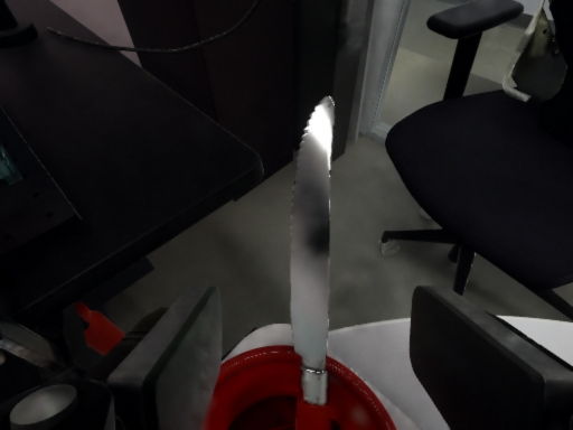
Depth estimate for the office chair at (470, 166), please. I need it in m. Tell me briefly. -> From where the picture was taken, the office chair at (470, 166) is about 0.723 metres away.
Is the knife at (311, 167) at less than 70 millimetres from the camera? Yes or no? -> no
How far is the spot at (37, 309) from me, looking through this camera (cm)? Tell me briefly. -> Looking through the camera, the spot at (37, 309) is about 18.9 centimetres away.
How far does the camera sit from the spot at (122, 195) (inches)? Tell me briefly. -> From the viewpoint of this photo, the spot at (122, 195) is 9.3 inches away.
